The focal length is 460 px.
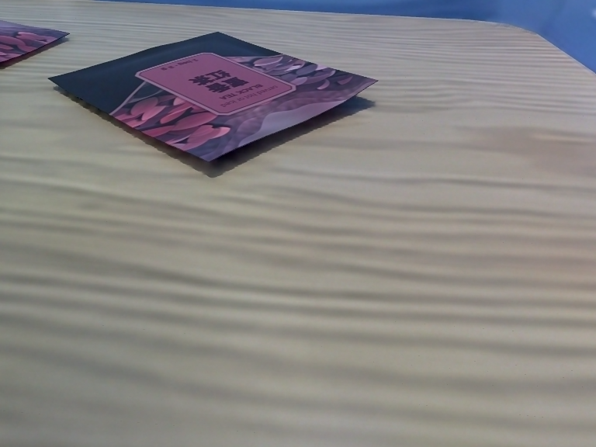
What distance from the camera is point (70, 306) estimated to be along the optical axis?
0.278 ft

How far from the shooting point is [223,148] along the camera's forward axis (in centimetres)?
12.6

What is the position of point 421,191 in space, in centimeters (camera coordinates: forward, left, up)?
(12.2, -3.3, 0.9)

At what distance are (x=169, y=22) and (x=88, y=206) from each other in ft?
0.570

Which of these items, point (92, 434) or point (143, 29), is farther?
point (143, 29)

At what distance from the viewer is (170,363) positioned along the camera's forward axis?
0.076 meters

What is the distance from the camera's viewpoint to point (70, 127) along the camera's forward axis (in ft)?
0.470

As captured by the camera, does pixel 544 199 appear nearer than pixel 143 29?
Yes

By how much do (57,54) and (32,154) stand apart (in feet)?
0.303

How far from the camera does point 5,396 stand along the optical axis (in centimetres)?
7.0

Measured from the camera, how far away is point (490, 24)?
27.5cm

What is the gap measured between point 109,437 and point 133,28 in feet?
0.730

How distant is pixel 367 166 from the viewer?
13.1 centimetres

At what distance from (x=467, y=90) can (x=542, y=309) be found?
0.119 m

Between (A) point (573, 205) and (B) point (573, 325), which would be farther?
(A) point (573, 205)

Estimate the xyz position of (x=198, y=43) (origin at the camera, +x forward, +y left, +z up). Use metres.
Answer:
(0.199, 0.043, 0.078)

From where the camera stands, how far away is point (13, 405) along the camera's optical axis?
69mm

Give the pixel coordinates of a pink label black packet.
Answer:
[211, 113]
